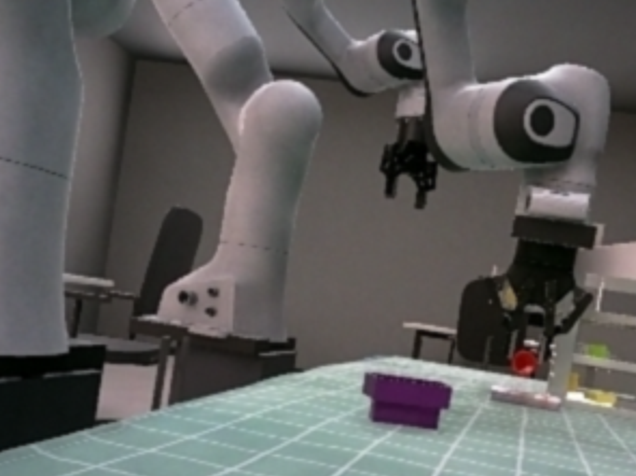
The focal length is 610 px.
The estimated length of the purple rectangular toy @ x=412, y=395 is 6.5 cm.
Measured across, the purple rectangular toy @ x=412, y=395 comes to 3.8 cm.
